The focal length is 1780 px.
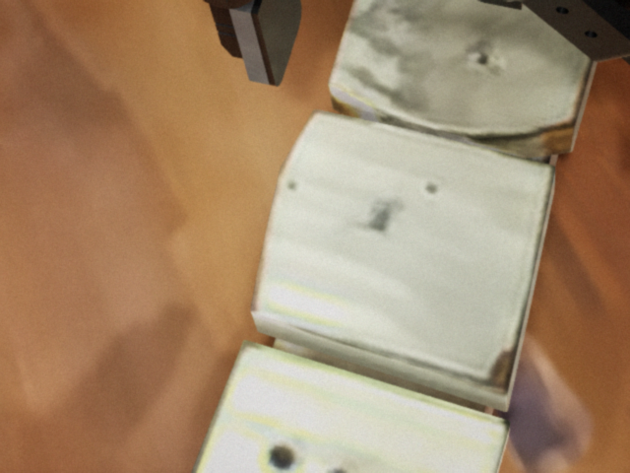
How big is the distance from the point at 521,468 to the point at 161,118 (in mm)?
140

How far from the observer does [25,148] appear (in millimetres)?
492

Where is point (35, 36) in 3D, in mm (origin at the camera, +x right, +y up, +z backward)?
(-80, 57, -507)

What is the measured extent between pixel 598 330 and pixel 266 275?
0.10 metres

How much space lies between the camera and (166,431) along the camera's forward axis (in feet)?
1.49

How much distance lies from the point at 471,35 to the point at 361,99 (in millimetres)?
31

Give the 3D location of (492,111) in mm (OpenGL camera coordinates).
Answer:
(43, 30, -425)

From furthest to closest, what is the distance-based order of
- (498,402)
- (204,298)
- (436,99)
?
(204,298)
(436,99)
(498,402)

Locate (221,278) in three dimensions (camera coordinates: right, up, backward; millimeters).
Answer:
(-25, -11, -471)

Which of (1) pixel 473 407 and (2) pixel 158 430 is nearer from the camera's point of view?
(1) pixel 473 407

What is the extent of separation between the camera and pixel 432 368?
15.69 inches

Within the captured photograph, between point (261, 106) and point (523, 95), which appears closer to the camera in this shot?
point (523, 95)

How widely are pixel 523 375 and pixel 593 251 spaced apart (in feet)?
0.13

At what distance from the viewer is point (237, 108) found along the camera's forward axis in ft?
1.61

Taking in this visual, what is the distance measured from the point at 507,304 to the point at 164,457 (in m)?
0.10

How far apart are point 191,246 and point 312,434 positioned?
9.5 centimetres

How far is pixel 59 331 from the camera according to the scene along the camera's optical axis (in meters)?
0.47

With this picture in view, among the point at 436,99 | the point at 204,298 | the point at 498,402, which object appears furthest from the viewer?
the point at 204,298

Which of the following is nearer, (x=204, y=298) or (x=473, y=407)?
(x=473, y=407)

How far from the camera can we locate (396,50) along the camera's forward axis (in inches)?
17.09

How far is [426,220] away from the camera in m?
0.41

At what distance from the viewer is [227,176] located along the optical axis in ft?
1.59

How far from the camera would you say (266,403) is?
40.0cm
